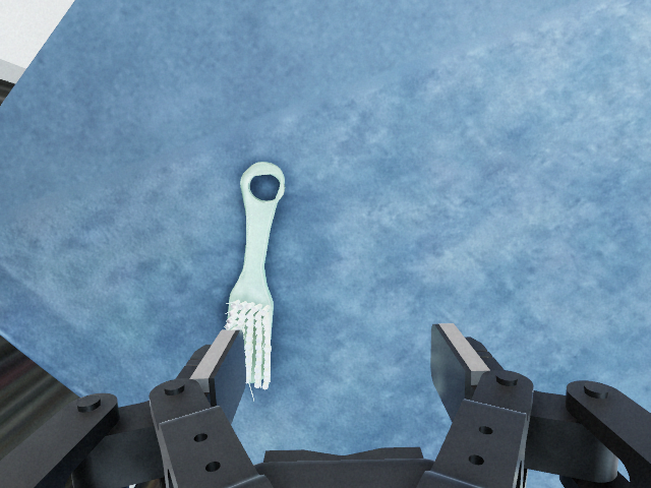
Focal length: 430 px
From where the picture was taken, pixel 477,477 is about 6.8 centimetres away.
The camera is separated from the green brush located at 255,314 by 30.5 centimetres.
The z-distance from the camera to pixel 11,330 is 31.7 centimetres.
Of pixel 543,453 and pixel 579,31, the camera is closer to pixel 543,453.
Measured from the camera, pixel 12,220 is 30.2 centimetres away.
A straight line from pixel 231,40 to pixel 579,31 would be 22.4 centimetres long.
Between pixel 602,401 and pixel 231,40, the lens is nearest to pixel 602,401.
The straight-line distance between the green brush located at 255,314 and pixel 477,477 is 24.9 centimetres.
